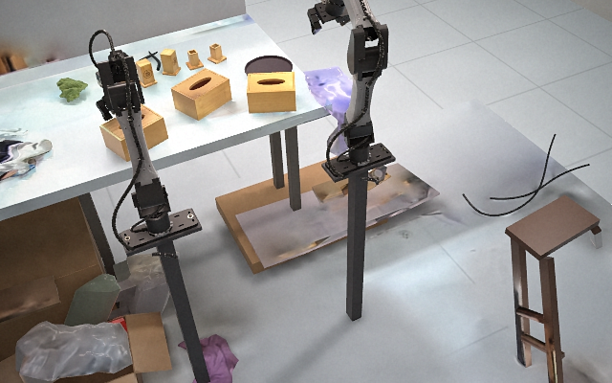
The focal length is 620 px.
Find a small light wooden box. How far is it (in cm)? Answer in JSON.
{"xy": [194, 64], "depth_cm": 230.3}
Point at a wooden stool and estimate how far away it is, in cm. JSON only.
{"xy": [537, 230], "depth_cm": 205.5}
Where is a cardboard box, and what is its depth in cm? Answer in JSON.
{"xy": [21, 304], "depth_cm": 204.7}
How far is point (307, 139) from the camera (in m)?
3.223
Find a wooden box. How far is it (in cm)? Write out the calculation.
Pixel: (270, 104)
Opposite edges: (246, 93), (295, 91)
Size in pixels = √((295 - 246)² + (93 - 91)²) = 49 px
Actual size ≈ 16.0 cm
Distance from the camera = focal length · actual size / size in pixels = 620 · 16.0 / 49 = 202.4 cm
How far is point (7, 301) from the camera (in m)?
2.058
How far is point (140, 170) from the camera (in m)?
1.559
